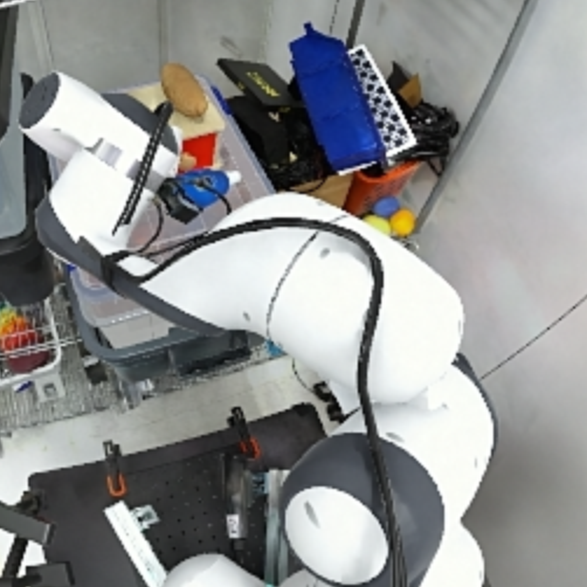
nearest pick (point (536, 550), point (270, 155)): point (270, 155)
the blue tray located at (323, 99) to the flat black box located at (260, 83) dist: 21.2 centimeters
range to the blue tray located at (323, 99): 103.5 centimeters
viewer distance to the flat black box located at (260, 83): 115.1 centimeters
